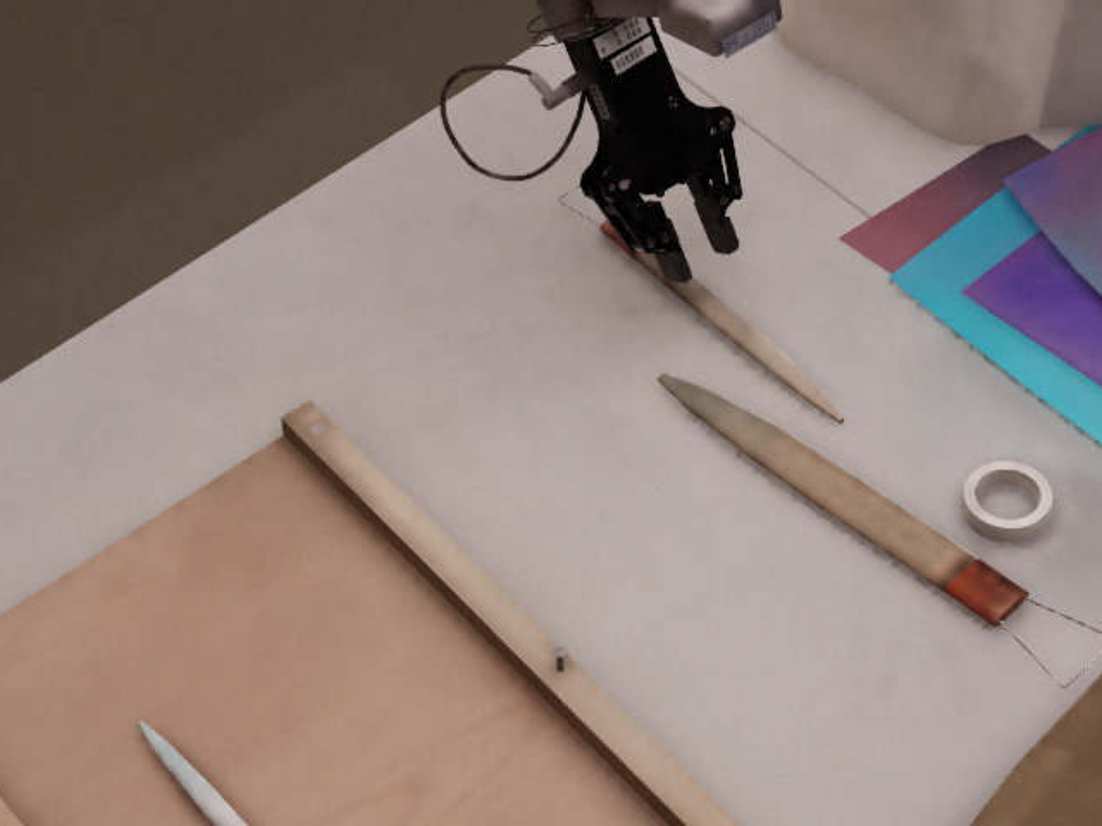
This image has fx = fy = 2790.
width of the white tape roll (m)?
0.05 m
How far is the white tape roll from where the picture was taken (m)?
1.46 m
